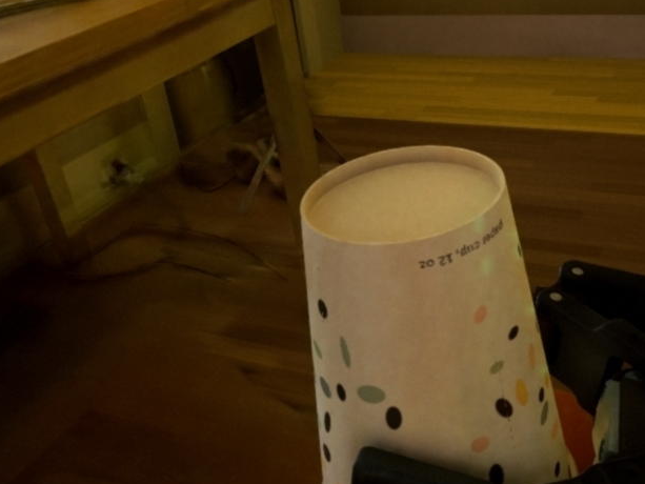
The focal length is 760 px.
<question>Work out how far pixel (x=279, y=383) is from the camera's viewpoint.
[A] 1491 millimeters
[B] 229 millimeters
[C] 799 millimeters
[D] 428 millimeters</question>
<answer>A</answer>
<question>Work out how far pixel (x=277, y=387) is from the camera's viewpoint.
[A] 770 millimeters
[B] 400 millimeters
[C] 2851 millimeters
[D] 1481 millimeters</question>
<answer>D</answer>
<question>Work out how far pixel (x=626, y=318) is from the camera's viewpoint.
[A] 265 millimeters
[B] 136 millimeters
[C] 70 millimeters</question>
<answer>A</answer>
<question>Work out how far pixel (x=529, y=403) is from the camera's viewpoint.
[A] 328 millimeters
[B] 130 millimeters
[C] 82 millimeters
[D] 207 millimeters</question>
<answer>D</answer>
